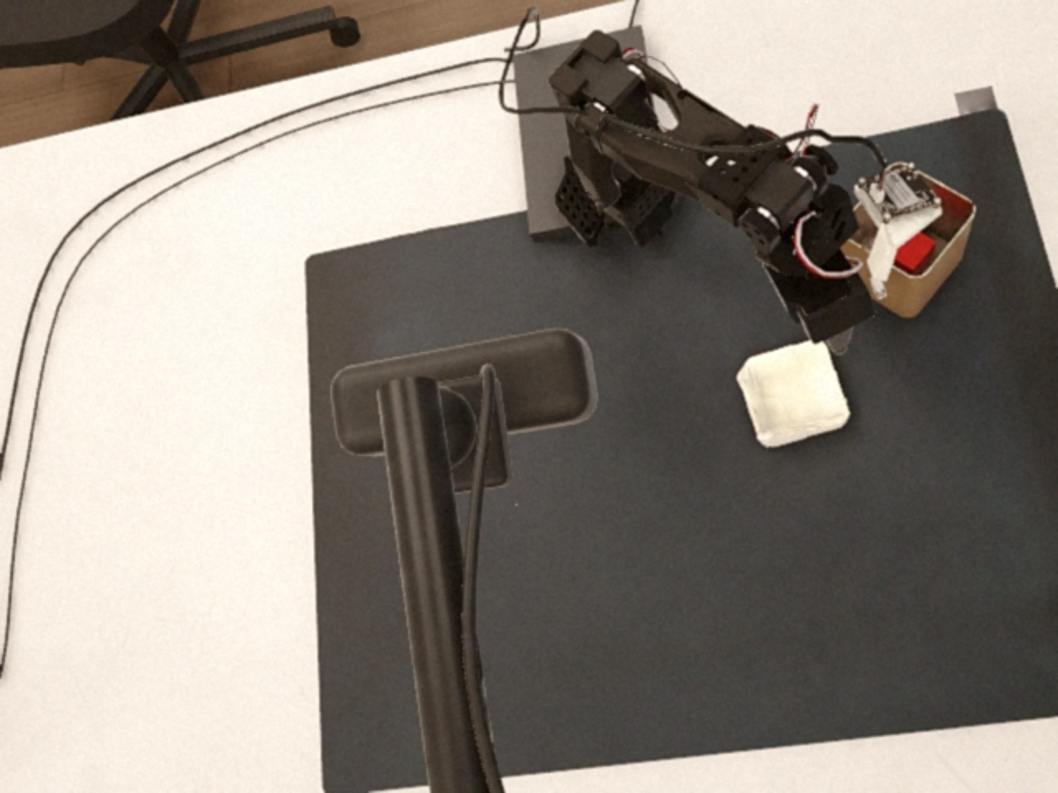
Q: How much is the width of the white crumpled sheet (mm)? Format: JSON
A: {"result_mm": 72}
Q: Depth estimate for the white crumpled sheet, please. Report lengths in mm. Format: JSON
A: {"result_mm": 884}
